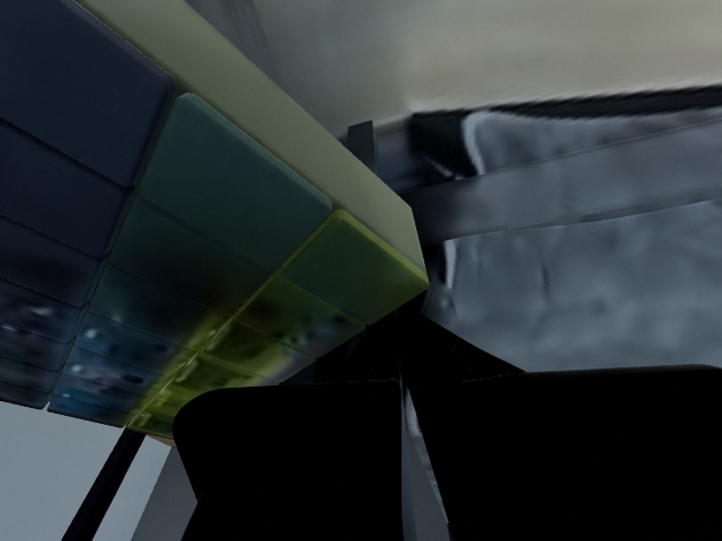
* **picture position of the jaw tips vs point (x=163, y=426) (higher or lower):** Higher.
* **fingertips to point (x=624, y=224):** 10.8 inches.
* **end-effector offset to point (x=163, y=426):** Left 4.3 inches; down 2.5 inches; forward 0.4 inches.
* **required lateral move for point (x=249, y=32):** Left.
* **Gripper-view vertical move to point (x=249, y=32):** Up.
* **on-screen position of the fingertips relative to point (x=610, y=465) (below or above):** Above.
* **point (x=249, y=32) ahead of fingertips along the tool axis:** 4.0 inches.
